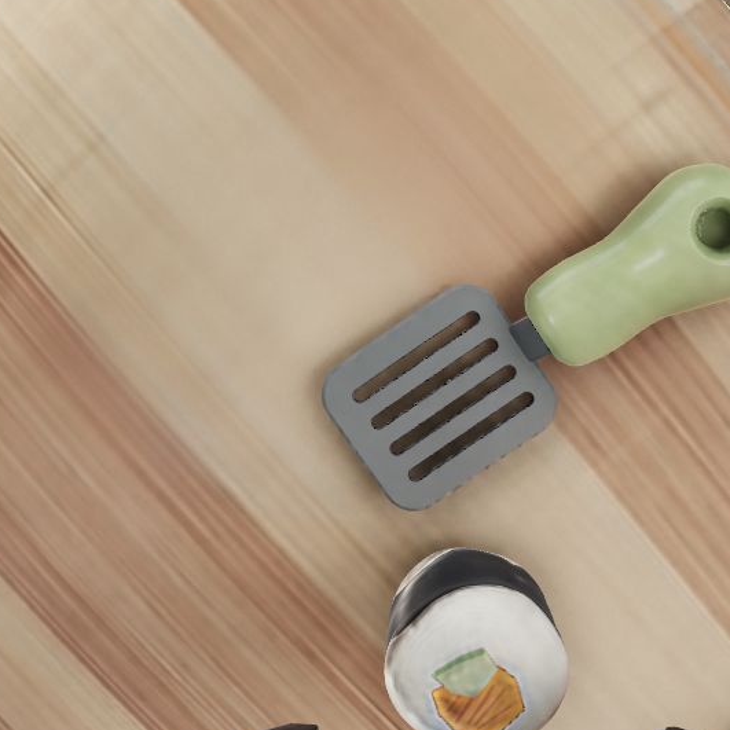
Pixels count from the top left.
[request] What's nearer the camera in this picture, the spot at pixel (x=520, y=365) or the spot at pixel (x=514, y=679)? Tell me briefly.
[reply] The spot at pixel (x=514, y=679), I think.
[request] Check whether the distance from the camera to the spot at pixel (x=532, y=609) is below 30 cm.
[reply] yes
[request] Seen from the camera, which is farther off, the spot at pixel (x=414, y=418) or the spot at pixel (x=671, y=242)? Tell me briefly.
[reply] The spot at pixel (x=414, y=418), I'd say.
